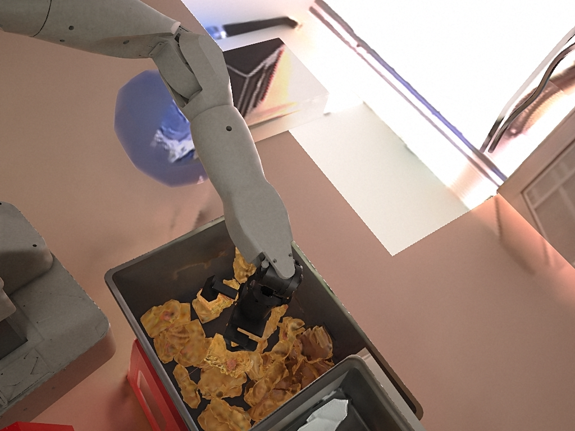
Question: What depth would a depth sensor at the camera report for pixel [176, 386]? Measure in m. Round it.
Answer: The camera is 1.09 metres from pixel [176, 386].

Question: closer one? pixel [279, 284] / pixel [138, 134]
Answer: Pixel [279, 284] is nearer.

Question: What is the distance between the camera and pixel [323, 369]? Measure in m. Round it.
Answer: It's 1.07 metres away.

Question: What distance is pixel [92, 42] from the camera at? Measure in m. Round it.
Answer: Somewhere near 0.73 metres.

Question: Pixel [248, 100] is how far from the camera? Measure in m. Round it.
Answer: Depth: 2.04 metres.

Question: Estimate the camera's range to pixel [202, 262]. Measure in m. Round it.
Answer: Close to 1.15 metres.

